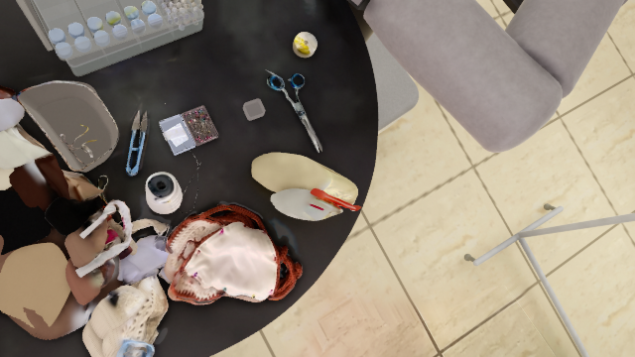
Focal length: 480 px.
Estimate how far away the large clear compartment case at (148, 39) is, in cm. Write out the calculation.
Actual size: about 21.1 cm
Opposite edges: (71, 69), (203, 18)
Size in the image = sqrt((203 - 71)^2 + (69 - 18)^2) = 142 px
Distance = focal length * actual size / size in the image = 480 * 21.1 / 142 = 71.3 cm
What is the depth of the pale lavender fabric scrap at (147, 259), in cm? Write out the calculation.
Actual size: about 6.4 cm
Opposite edges: (119, 261), (166, 259)
Size in the image = sqrt((166 - 119)^2 + (261 - 259)^2) = 47 px
Distance = focal length * actual size / size in the image = 480 * 6.4 / 47 = 65.4 cm
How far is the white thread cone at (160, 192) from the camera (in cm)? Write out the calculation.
Actual size: about 5.0 cm
Opposite edges: (146, 192), (181, 192)
Size in the image = 181 - 146 = 35 px
Distance = focal length * actual size / size in the image = 480 * 5.0 / 35 = 68.6 cm
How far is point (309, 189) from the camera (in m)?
0.733
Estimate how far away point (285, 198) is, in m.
0.716
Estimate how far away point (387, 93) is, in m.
1.471
